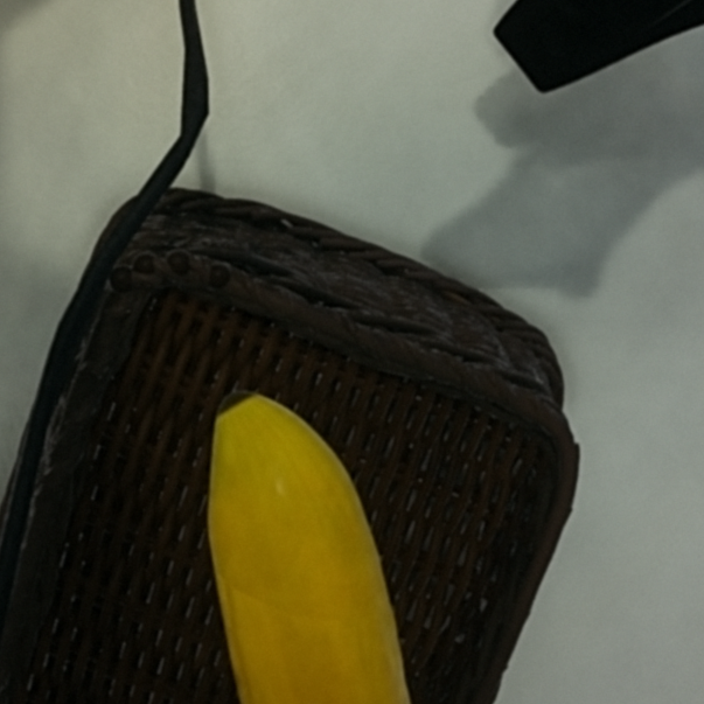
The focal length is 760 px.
Question: What distance is the yellow banana near (x=302, y=504) from the camera at? Use cm.
Answer: approx. 13.5 centimeters

Question: The surface at (x=430, y=137) — depth? Use cm.
Answer: approx. 29.6 centimeters

Question: From the camera, how far is the surface at (x=695, y=437)? Use cm.
Answer: approx. 32.5 centimeters

Question: What is the distance between the camera and the surface at (x=179, y=487)? Use cm.
Answer: approx. 19.8 centimeters

Question: Say how much deeper the surface at (x=318, y=132) sits than the surface at (x=55, y=661). Use cm.
Answer: approx. 9.7 centimeters

Question: Say the depth of the surface at (x=291, y=355). Use cm.
Answer: approx. 19.6 centimeters

Question: Report the depth value at the surface at (x=333, y=169). Use cm.
Answer: approx. 29.0 centimeters

